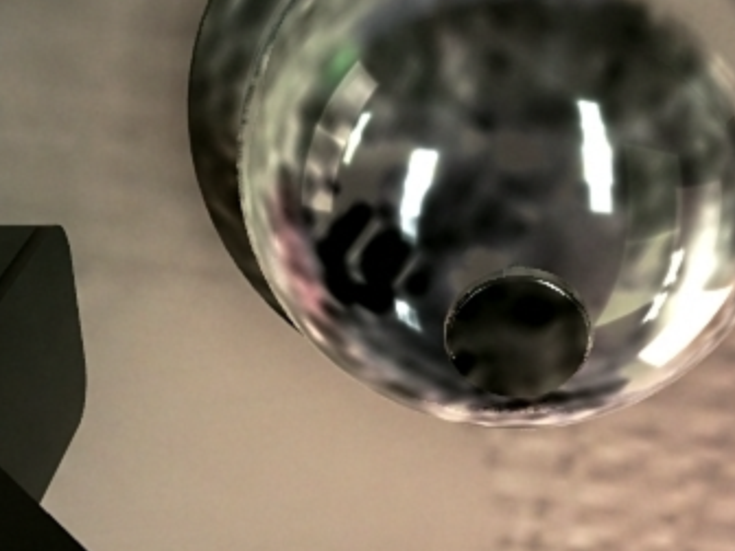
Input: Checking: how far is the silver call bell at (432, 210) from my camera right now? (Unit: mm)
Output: about 155 mm
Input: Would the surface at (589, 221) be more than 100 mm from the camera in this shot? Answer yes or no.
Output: yes
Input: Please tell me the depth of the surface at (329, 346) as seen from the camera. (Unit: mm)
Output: about 174 mm
